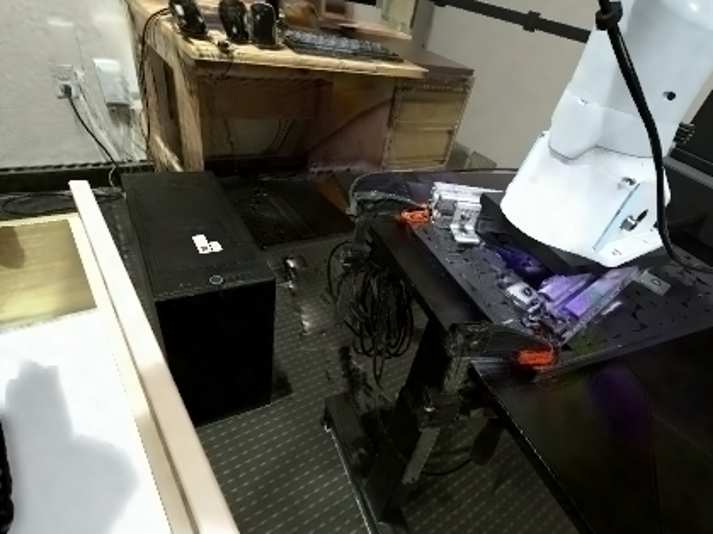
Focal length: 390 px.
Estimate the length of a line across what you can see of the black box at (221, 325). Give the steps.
Actual size ≈ 68.4 cm
Edges: (182, 171), (243, 413)
Size in pixels = √((243 - 182)² + (413 - 171)²) = 250 px
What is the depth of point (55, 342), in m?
0.512
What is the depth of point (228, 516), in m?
0.236
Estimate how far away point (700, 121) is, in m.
0.743
